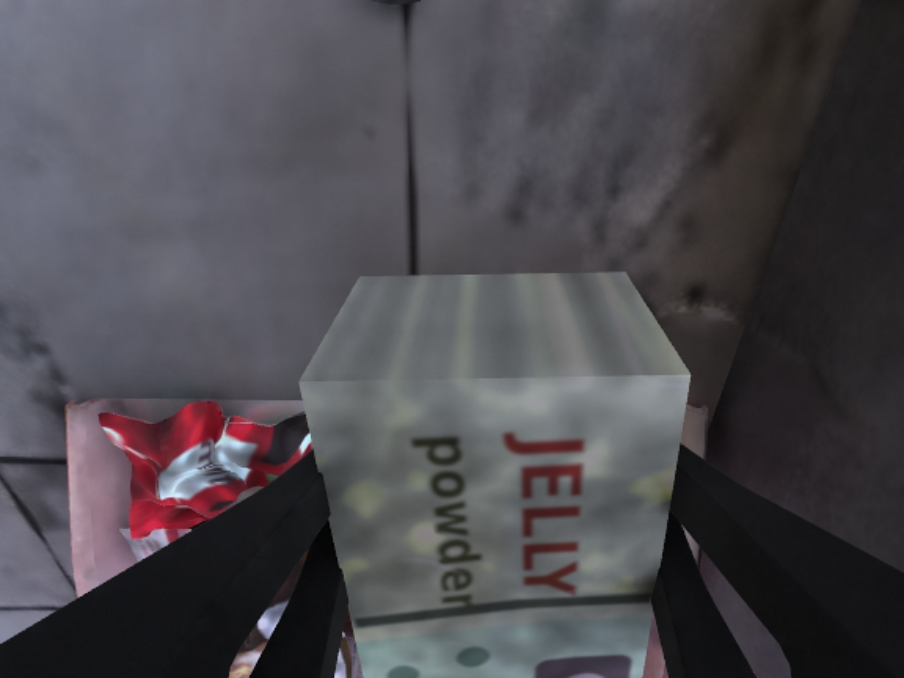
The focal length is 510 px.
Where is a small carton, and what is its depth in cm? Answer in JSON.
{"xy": [562, 476], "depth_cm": 8.7}
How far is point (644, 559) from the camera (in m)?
0.098
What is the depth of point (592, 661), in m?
0.114
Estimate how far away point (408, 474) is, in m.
0.086
